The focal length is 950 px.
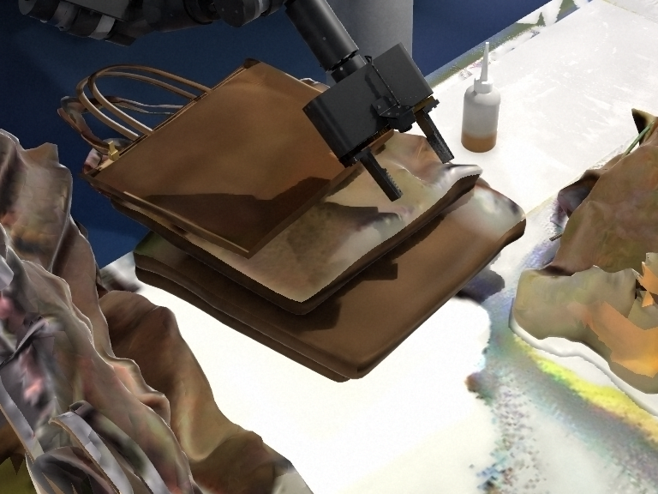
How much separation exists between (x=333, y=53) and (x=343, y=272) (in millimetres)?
262

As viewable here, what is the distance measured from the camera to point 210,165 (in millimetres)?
1248

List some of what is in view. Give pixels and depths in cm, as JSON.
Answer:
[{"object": "squeeze bottle", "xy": [476, 106], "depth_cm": 143.7}, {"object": "brown bag", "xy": [250, 147], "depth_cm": 127.1}]

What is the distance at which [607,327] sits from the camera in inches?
46.93

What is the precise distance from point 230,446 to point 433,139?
452 millimetres

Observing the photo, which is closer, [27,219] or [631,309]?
[27,219]

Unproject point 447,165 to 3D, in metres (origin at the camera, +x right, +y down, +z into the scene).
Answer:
(0.157, -0.108, 1.259)

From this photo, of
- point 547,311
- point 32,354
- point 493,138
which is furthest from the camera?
point 493,138

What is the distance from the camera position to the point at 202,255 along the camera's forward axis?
120.7 cm

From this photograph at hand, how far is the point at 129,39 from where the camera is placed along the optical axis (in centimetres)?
136.4

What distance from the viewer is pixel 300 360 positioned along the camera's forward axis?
1.20m

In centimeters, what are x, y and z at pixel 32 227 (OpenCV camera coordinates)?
(-27.4, -1.8, 88.0)

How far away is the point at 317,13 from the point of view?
3.669ft

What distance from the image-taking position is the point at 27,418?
668 millimetres

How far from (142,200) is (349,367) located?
13.42 inches

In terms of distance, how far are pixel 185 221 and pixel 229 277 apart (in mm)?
89

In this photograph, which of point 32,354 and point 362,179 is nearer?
point 32,354

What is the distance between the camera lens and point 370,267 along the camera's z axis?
47.40 inches
